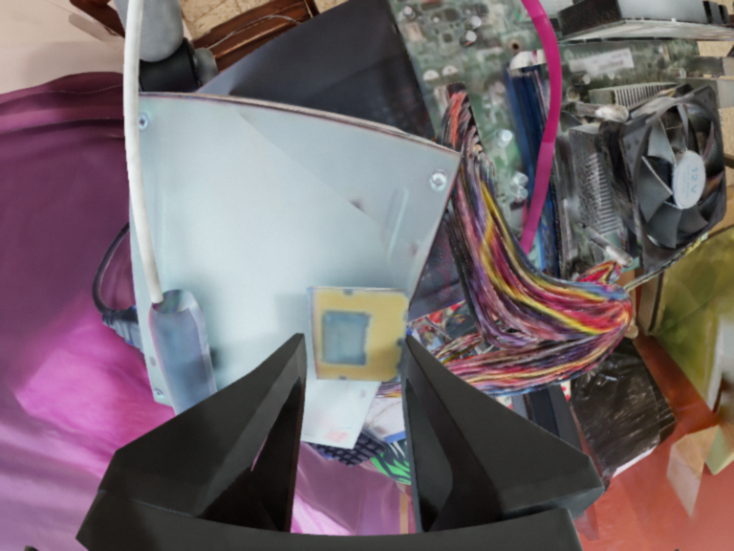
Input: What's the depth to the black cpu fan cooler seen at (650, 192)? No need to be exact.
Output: Approx. 12 cm
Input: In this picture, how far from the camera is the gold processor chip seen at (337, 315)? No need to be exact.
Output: Approx. 10 cm
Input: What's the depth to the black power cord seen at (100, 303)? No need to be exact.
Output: Approx. 16 cm
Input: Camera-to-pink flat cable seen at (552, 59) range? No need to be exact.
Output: Approx. 10 cm
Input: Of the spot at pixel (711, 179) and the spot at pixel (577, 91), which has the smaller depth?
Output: The spot at pixel (711, 179)
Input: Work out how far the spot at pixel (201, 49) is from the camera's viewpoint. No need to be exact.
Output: Approx. 26 cm
